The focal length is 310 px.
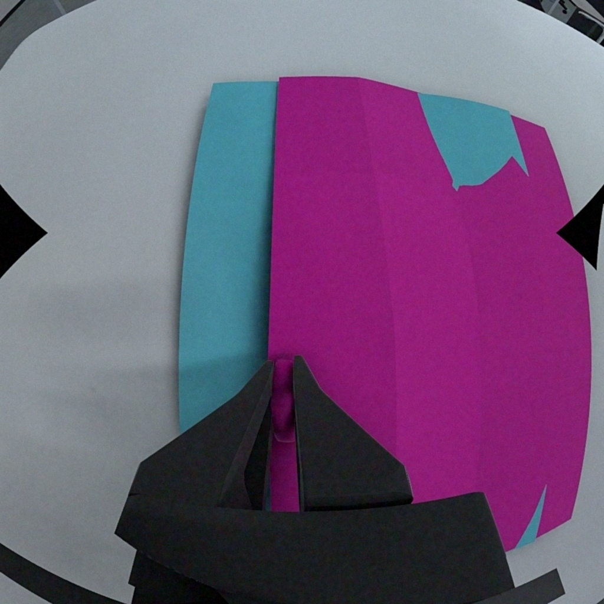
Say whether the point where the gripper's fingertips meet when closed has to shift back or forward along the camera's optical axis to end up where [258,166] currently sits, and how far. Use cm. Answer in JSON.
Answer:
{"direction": "forward", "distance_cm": 3.2}

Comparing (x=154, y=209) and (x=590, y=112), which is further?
(x=590, y=112)

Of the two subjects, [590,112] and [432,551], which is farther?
[590,112]

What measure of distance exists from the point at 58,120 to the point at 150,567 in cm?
31.5

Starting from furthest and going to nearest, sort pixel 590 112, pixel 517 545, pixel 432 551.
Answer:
pixel 590 112, pixel 517 545, pixel 432 551

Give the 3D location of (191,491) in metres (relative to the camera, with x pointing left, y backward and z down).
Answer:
(0.020, -0.047, 0.034)

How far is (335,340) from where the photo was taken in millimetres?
130

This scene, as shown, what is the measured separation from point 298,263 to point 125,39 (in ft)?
1.024

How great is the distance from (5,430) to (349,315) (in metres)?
0.248

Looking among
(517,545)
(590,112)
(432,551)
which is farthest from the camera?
(590,112)

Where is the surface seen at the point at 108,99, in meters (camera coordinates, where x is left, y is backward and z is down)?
(0.157, -0.183, -0.165)

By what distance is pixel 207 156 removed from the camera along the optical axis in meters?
0.156

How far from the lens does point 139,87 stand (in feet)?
0.605

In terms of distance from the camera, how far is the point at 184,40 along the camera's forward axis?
0.639 feet

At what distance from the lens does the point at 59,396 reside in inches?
5.69

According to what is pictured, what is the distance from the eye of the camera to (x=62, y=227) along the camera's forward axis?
16.3 centimetres

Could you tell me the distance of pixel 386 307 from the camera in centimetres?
13.2

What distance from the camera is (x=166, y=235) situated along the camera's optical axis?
0.161m

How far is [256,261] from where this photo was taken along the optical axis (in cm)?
15.1

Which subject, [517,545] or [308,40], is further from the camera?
[308,40]

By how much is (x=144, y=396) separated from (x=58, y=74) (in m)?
0.344

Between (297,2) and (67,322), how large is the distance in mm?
339

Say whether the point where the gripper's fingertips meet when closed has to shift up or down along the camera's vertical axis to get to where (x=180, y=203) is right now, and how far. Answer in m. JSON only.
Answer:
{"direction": "up", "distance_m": 0.084}

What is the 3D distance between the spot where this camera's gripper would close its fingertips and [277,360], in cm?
0.5

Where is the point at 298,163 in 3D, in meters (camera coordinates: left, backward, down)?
(0.002, -0.153, -0.072)

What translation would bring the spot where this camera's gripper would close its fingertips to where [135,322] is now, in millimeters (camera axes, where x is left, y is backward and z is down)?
(82, -27, -17)

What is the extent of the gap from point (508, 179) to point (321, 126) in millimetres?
124
